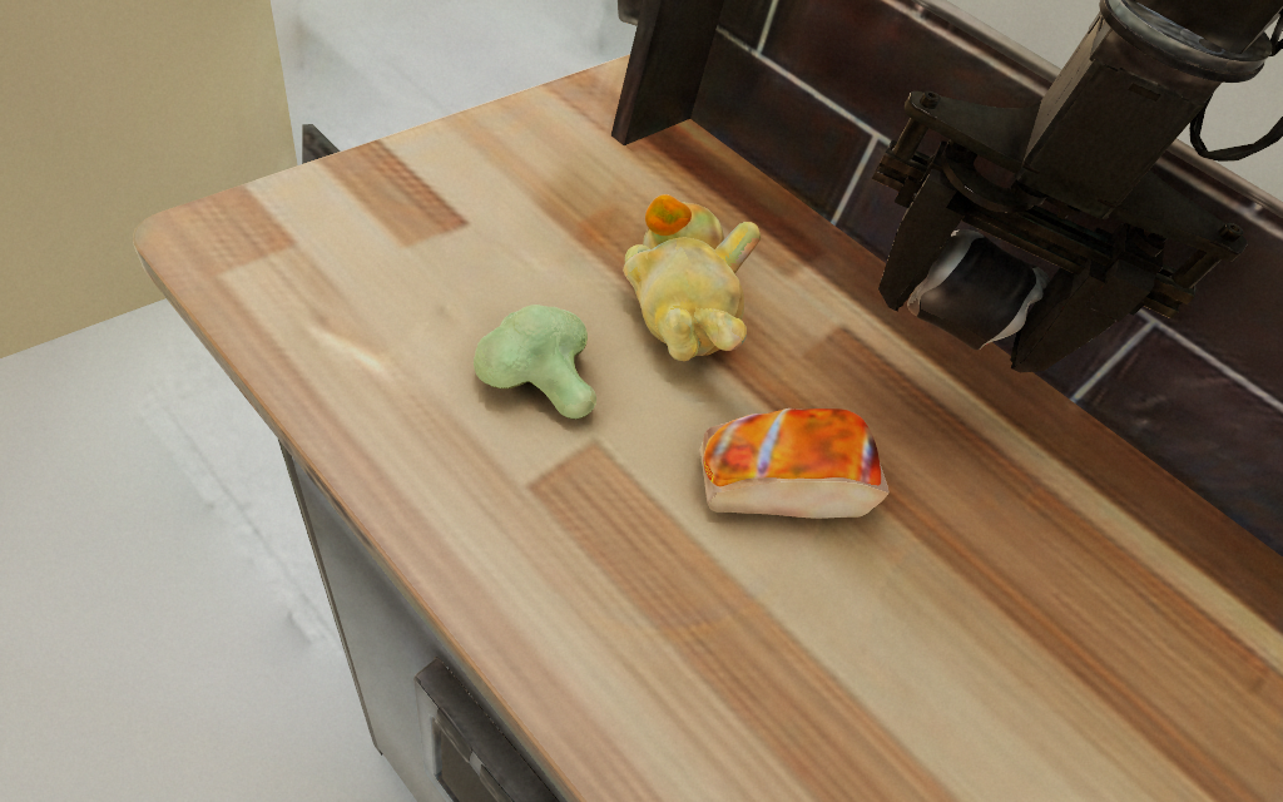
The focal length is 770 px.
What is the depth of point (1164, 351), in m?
0.28
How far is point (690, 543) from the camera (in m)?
0.24
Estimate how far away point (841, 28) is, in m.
0.31
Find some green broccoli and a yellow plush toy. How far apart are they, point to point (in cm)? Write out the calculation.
Green broccoli: pixel (546, 355), depth ~ 24.8 cm
Yellow plush toy: pixel (692, 282), depth ~ 26.6 cm
Gap in the image plane ~ 5.5 cm
Depth gap = 26.6 - 24.8 = 1.8 cm
Total distance = sqrt(gap in the image plane**2 + depth gap**2) = sqrt(5.5**2 + 1.8**2) = 5.8 cm
